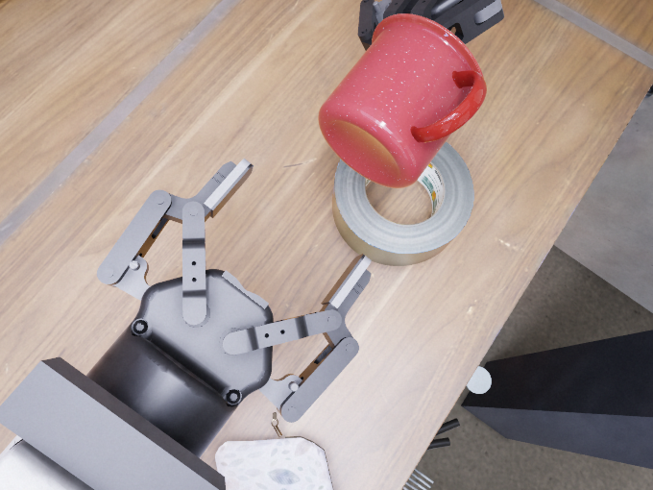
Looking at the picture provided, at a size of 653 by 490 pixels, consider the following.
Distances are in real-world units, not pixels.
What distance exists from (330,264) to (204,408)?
0.924 feet

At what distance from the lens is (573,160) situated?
0.559m

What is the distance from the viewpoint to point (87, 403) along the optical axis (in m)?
0.194

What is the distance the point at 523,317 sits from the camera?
138.4 cm

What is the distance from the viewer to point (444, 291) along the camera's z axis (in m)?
0.509

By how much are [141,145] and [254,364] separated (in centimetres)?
36.2

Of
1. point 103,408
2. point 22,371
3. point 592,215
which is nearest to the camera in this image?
point 103,408

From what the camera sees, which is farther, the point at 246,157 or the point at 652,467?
the point at 652,467

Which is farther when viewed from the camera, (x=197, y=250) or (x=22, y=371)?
(x=22, y=371)

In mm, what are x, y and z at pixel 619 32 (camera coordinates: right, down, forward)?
(373, -270, 616)

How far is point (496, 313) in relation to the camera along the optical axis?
50.4 centimetres

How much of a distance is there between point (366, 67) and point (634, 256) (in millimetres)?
1223

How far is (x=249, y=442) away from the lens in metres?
0.451

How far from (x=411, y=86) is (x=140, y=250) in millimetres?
184

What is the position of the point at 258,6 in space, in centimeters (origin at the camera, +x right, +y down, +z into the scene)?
(-8.3, -29.4, 60.6)

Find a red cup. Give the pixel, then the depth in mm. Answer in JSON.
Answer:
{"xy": [395, 137], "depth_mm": 291}

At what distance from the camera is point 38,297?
0.492m

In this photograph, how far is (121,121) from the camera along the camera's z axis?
552mm
